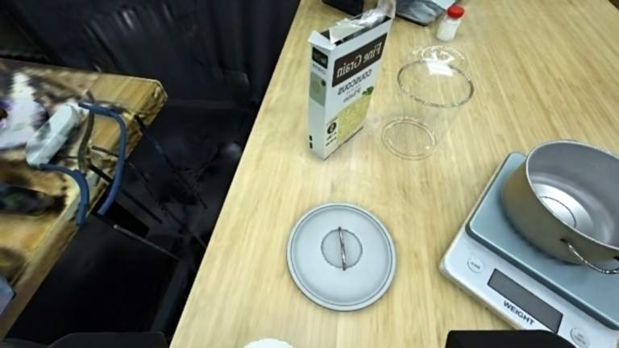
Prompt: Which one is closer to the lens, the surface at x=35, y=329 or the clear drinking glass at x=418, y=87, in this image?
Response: clear drinking glass at x=418, y=87

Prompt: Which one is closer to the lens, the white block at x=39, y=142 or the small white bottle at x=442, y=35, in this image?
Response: white block

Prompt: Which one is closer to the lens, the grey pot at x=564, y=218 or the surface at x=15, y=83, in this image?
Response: grey pot at x=564, y=218

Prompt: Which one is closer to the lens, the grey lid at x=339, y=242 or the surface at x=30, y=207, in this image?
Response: grey lid at x=339, y=242

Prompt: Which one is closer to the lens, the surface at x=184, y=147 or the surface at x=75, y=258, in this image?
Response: surface at x=75, y=258

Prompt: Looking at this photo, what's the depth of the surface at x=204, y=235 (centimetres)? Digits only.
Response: 113.1

